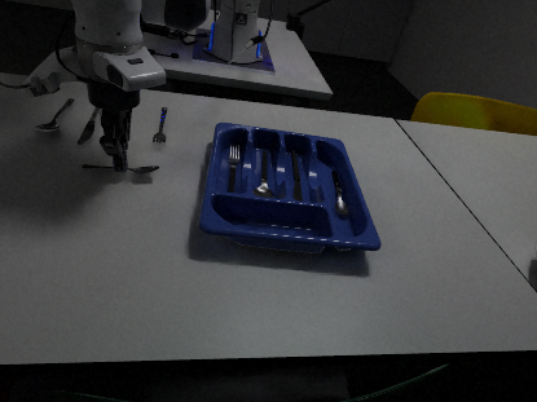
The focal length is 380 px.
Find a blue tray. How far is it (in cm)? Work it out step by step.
Location: (298, 219)
Edge pixels: (205, 179), (365, 202)
Size in the image = √((365 − 205)² + (202 − 179)²) = 162 px
Real size ≈ 28.2 cm
Distance from the camera = focal length × real size ÷ size in the image = 380 × 28.2 ÷ 162 = 66.1 cm
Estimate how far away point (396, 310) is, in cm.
54.8
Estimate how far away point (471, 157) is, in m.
1.01
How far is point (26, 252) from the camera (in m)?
0.51
